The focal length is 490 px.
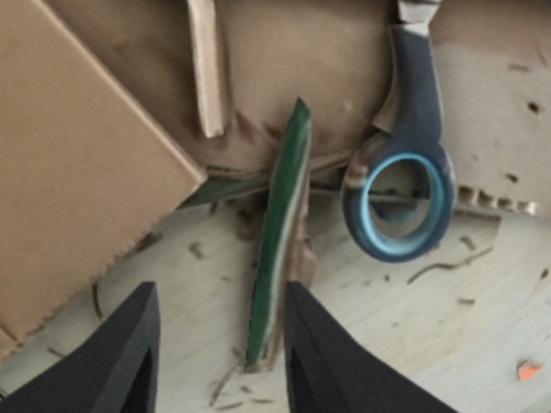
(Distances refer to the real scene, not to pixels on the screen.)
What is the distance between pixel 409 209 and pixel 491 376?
90 mm

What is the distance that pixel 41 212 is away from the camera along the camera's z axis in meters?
0.12

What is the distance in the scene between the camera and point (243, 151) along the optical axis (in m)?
0.13

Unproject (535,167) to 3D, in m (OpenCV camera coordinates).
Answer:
(0.082, -0.010, 0.138)

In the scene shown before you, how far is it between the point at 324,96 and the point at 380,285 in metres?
0.07

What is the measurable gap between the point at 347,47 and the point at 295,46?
0.01m

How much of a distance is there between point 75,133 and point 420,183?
3.76 inches

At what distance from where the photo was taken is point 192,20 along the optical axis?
0.10 meters

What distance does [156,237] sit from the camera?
0.455 ft

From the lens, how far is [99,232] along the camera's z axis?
0.412 feet

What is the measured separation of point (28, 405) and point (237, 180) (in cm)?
8.4

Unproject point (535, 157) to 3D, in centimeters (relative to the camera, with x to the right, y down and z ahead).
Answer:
(8.2, -1.3, 13.7)

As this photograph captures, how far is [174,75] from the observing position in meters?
0.12

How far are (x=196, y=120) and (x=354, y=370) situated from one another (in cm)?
7.8

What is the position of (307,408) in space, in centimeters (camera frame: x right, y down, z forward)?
(0.7, 4.1, 9.4)

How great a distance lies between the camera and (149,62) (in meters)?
0.12

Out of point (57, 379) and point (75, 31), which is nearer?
point (57, 379)

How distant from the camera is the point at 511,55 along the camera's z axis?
0.12 m

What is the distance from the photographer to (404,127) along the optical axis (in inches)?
4.65
